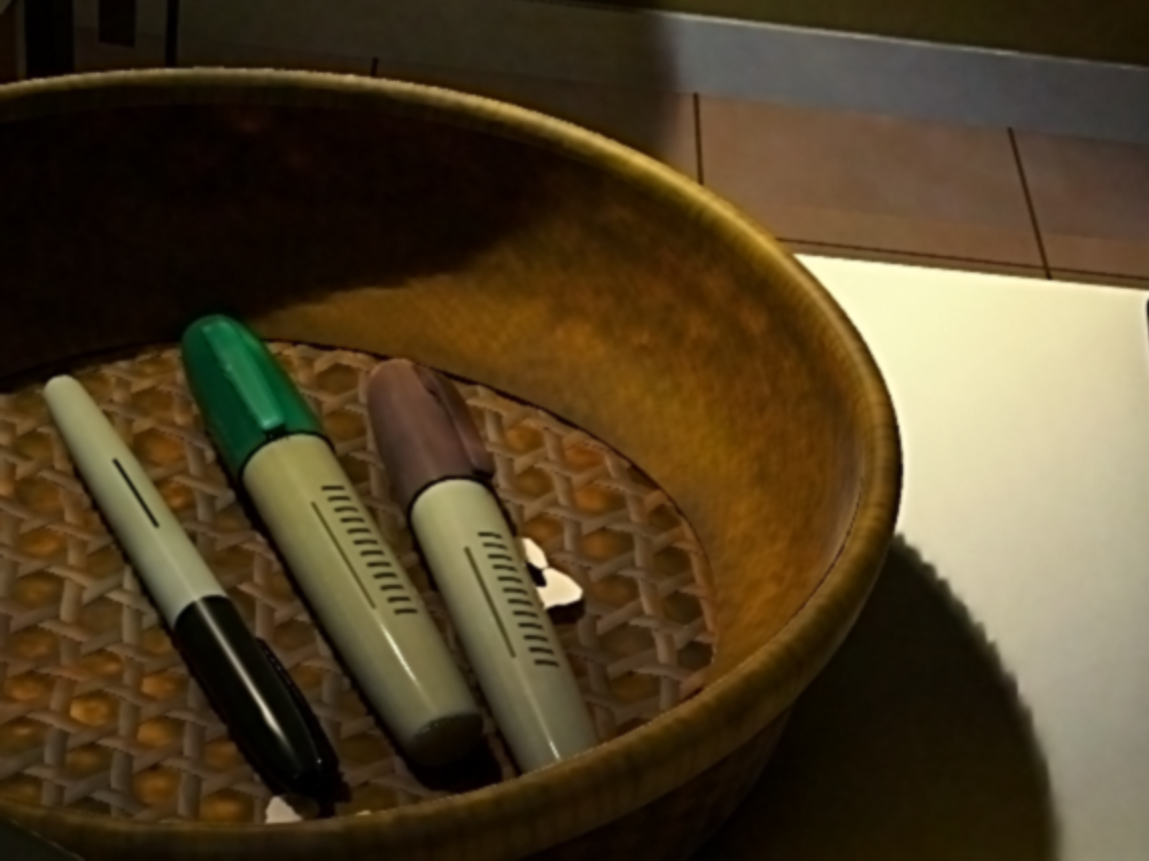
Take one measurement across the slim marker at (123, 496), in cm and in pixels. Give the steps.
Physical size: about 1.2 cm
Endpoints: (100, 511), (151, 480)
Size in pixels = sqrt((151 - 100)^2 + (511 - 480)^2) = 60 px
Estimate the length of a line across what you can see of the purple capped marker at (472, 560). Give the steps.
Physical size: about 1.7 cm
Endpoints: (433, 577), (515, 544)
Size in pixels = sqrt((515 - 433)^2 + (577 - 544)^2) = 88 px
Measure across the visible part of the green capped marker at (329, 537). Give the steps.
Physical size: about 1.9 cm
Endpoints: (288, 563), (370, 513)
Size in pixels = sqrt((370 - 288)^2 + (563 - 513)^2) = 96 px
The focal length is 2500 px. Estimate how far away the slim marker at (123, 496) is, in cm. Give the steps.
Distance = focal length * physical size / size in pixels = 2500 * 1.2 / 60 = 50.0 cm
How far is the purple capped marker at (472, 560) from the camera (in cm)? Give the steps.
Distance = focal length * physical size / size in pixels = 2500 * 1.7 / 88 = 48.3 cm
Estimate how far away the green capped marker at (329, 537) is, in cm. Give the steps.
Distance = focal length * physical size / size in pixels = 2500 * 1.9 / 96 = 49.5 cm
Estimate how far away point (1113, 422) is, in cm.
61.6
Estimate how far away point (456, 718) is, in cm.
46.4
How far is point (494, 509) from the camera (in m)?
0.51
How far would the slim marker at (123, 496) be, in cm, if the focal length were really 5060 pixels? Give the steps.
Distance = focal length * physical size / size in pixels = 5060 * 1.2 / 60 = 101.2 cm
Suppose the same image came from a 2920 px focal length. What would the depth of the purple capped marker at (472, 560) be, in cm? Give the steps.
Distance = focal length * physical size / size in pixels = 2920 * 1.7 / 88 = 56.4 cm
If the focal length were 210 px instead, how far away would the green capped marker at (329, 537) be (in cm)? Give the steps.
Distance = focal length * physical size / size in pixels = 210 * 1.9 / 96 = 4.2 cm
